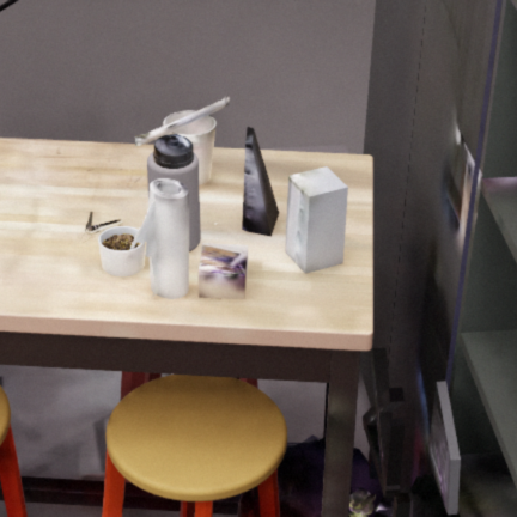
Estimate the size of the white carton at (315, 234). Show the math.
Physical size ≈ 18.0 cm
Opposite edges: (313, 271), (319, 168)
Apparent size = sqrt((319 - 313)^2 + (271 - 168)^2) = 103 px
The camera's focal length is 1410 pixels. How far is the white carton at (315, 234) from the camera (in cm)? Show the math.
Depth = focal length * physical size / apparent size = 1410 * 18.0 / 103 = 246.4 cm
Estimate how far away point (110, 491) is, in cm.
263.8
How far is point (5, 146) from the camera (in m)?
2.824
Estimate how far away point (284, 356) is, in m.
2.367
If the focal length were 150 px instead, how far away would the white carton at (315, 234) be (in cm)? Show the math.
Depth = focal length * physical size / apparent size = 150 * 18.0 / 103 = 26.2 cm
